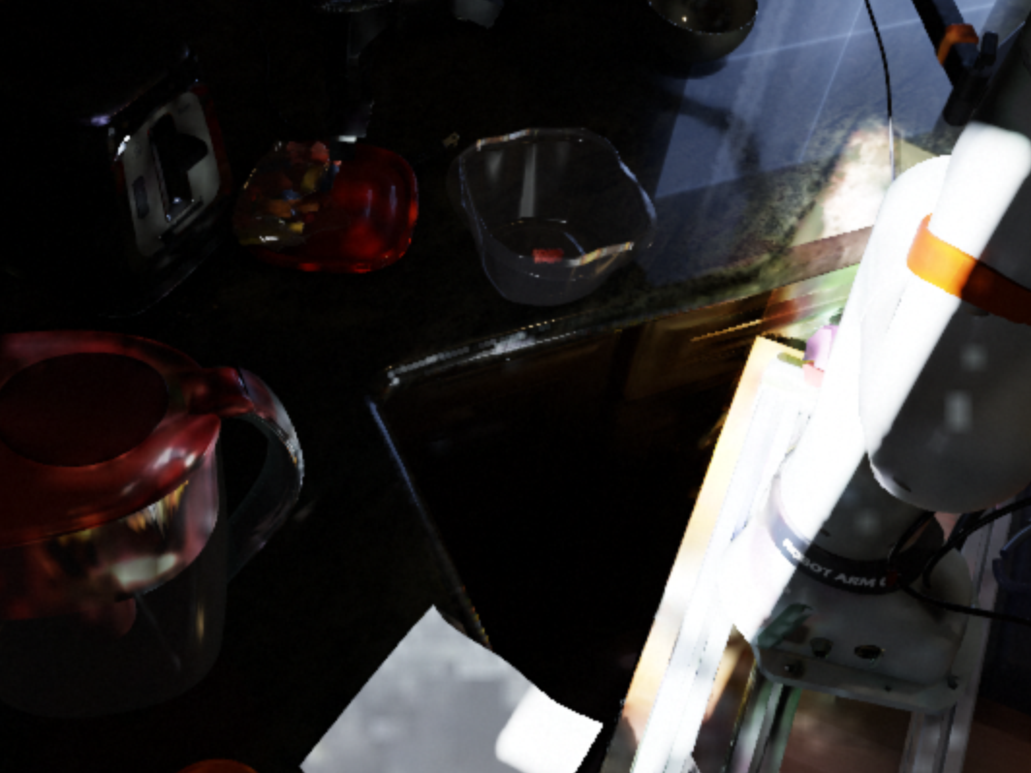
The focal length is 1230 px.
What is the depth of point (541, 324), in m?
1.092
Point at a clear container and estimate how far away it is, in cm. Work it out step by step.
Pixel: (539, 194)
Edge pixels: (515, 131), (594, 290)
Size in the image = √((594 - 515)² + (290 - 131)²) = 178 px
Physical size ≈ 15.8 cm
Distance = focal length · physical size / size in the image = 1230 · 15.8 / 178 = 109.2 cm
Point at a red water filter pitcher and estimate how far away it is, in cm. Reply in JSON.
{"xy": [132, 572], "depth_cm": 69.5}
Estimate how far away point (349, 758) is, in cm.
85.1
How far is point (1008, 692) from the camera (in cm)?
103.3
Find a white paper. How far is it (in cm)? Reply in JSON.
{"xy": [427, 760], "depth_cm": 85.7}
